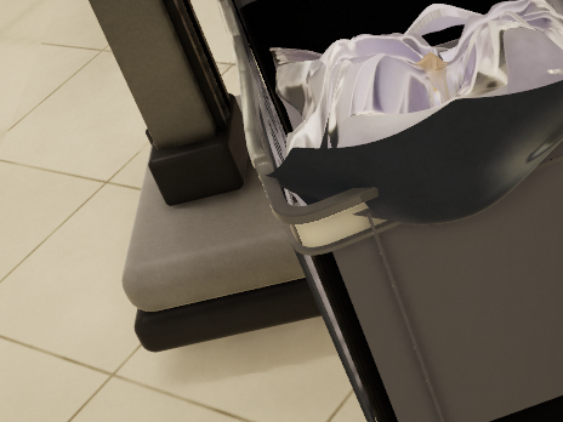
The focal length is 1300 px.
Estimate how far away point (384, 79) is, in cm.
118.7
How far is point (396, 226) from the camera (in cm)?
109.9
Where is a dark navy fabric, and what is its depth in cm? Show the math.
Position in the image: (468, 152)
Endpoints: (441, 109), (477, 213)
Size in pixels = sqrt((477 - 441)^2 + (213 - 109)^2) = 110 px
Real size: about 9.4 cm
Depth = focal length * real size / size in pixels = 1300 * 9.4 / 110 = 111.1 cm
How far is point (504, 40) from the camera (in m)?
1.123
